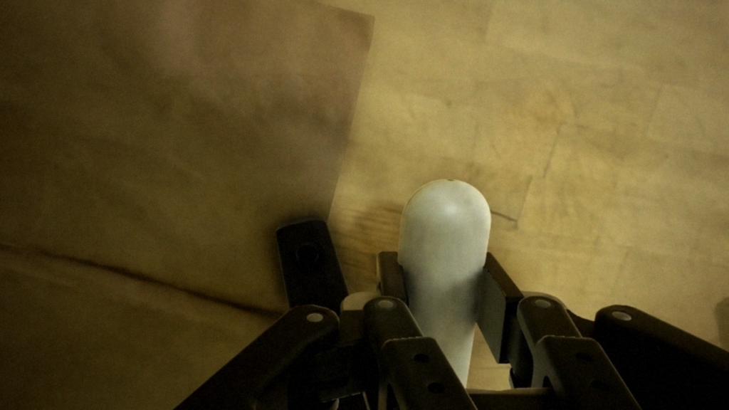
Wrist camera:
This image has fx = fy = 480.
[request] What's the depth to pixel (28,60)? Use metres.
[reply] 0.178
[request] Tell me how far into the scene pixel (337,104) sits, measured from the camera. Use metres.
[reply] 0.186
[request] So how far away from us is pixel (149,13) in this picture? Use metres.
[reply] 0.175
[request] the camera and pixel (251,161) more than 0.1m apart? (Y/N)
[reply] Y
[request] Say how far pixel (116,90) is from pixel (178,238). Use metres.
[reply] 0.062
[request] How far are pixel (251,161) and pixel (149,13) from each other? Use metres.
[reply] 0.065
[request] What is the distance between the camera and pixel (116,90)? Use metres.
[reply] 0.182
